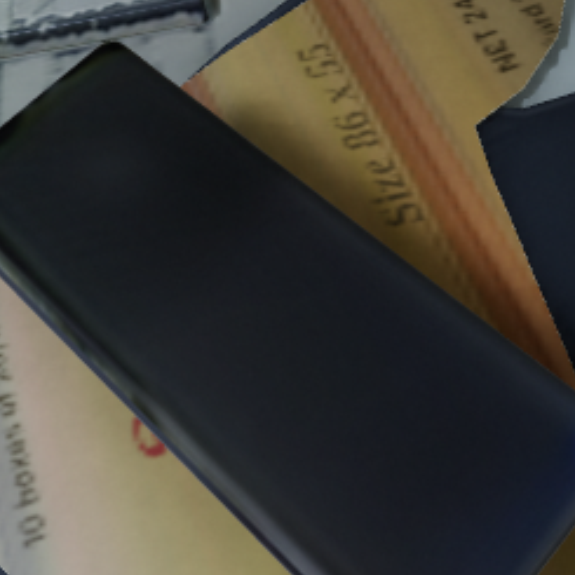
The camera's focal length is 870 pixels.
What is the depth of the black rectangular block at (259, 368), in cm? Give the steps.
Physical size ≈ 5.2 cm
Edges: (173, 455), (384, 244)
Size in pixels = sqrt((384 - 173)^2 + (455 - 244)^2) = 298 px
Distance from the camera = focal length * physical size / size in pixels = 870 * 5.2 / 298 = 15.2 cm
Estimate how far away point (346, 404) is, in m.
0.14
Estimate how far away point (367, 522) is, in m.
0.13
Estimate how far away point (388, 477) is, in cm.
13.6
